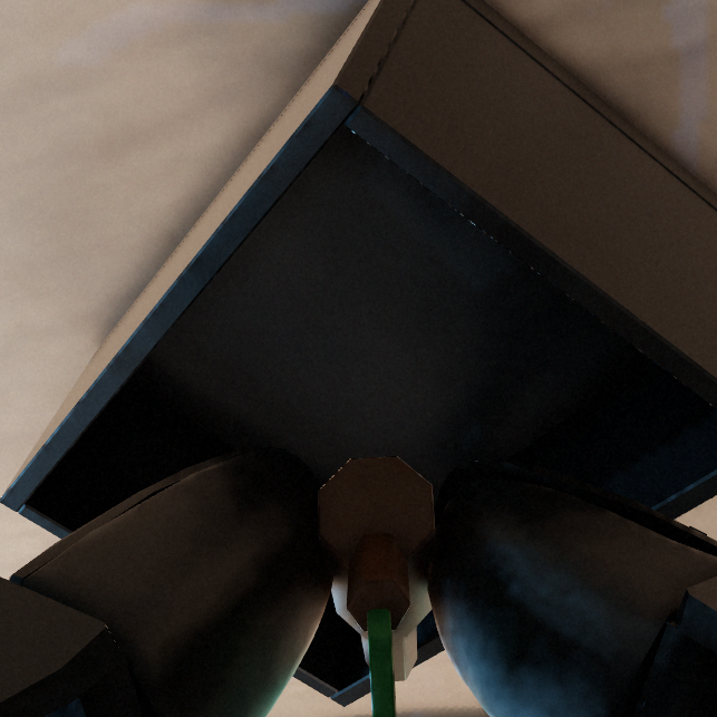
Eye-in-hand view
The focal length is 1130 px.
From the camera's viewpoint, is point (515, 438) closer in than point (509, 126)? Nope
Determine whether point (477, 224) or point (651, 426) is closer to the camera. Point (477, 224)
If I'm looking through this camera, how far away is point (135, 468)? 17.1 centimeters
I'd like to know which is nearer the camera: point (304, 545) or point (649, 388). Point (304, 545)
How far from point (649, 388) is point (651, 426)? 0.8 centimeters
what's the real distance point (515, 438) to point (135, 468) 5.7 centimeters
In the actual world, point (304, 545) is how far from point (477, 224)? 3.4 centimeters
